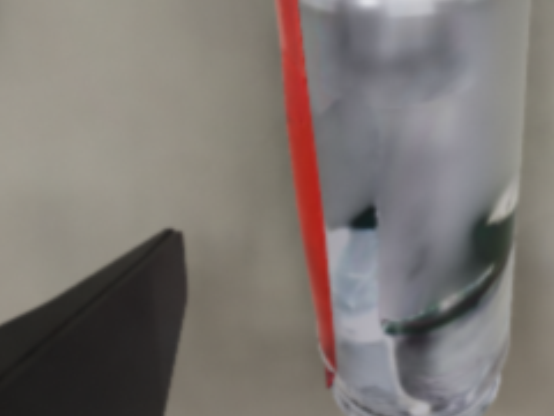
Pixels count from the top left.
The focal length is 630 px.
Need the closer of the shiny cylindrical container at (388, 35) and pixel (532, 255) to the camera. shiny cylindrical container at (388, 35)
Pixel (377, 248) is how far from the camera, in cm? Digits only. 12.7
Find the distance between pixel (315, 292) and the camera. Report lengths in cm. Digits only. 14.7
